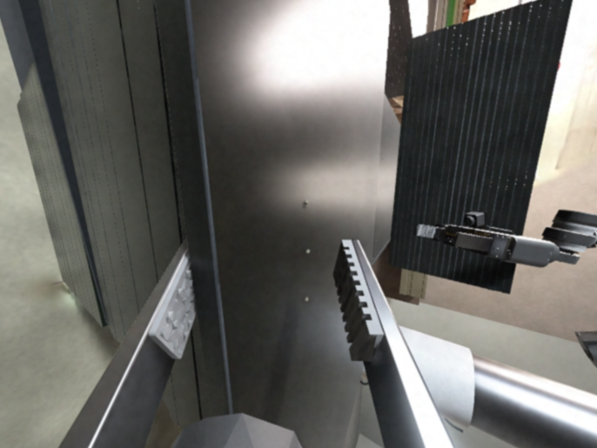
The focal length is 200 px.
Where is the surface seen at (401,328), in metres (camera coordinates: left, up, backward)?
(-0.302, -0.317, -0.626)

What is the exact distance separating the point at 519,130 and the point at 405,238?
0.370 m

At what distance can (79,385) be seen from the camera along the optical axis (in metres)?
0.477

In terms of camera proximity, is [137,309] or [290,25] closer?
[290,25]

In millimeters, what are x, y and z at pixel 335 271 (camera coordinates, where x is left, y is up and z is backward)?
(-17, -23, -98)

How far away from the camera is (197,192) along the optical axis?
0.065m

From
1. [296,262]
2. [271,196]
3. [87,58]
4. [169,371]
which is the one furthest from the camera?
[87,58]

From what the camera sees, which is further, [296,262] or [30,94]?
[30,94]

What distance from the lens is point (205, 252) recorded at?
0.225 ft

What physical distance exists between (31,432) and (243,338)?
2.652 ft

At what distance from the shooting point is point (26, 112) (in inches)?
12.73

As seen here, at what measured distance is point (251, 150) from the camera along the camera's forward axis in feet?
0.259

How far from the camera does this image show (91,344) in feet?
1.620

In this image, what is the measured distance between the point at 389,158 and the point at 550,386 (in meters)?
0.606

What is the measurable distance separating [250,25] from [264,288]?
10.4 cm

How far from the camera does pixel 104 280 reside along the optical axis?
24.7 cm

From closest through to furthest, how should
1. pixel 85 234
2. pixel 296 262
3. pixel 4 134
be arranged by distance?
pixel 296 262 → pixel 85 234 → pixel 4 134

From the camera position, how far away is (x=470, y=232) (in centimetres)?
41.7

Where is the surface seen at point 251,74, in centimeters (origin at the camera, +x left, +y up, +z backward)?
(1.8, 5.5, -7.6)

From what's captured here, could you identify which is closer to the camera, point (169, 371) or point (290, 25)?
point (169, 371)

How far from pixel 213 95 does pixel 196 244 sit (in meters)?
0.049

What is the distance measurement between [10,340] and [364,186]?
0.768m

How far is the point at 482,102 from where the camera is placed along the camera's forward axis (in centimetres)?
57.0
